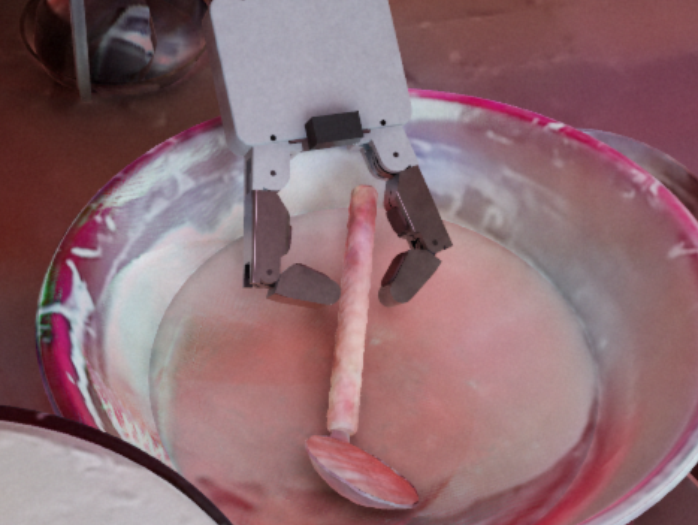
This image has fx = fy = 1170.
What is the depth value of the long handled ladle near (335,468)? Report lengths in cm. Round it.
~84 centimetres.
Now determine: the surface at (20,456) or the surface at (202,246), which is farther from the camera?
The surface at (202,246).
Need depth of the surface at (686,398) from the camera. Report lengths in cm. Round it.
~86 centimetres.
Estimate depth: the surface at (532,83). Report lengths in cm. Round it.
~214 centimetres.
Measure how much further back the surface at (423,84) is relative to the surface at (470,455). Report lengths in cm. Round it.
~118 centimetres.
